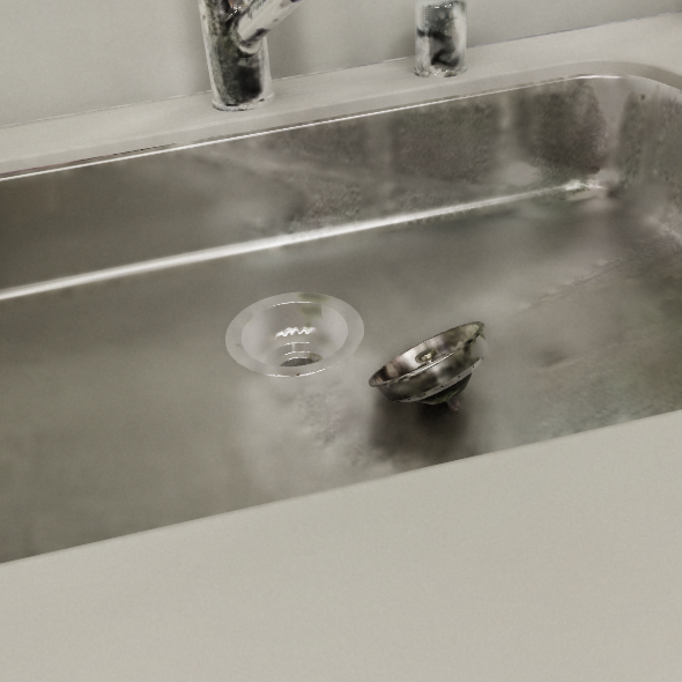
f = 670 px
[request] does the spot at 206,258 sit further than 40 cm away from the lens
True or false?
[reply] True
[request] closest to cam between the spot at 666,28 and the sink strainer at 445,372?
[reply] sink strainer at 445,372
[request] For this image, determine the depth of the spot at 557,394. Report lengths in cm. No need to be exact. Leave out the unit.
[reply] 48
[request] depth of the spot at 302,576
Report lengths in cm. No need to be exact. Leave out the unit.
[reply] 22
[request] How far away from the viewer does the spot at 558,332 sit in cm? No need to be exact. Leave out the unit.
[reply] 53
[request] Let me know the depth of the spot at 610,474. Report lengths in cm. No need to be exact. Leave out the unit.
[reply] 25
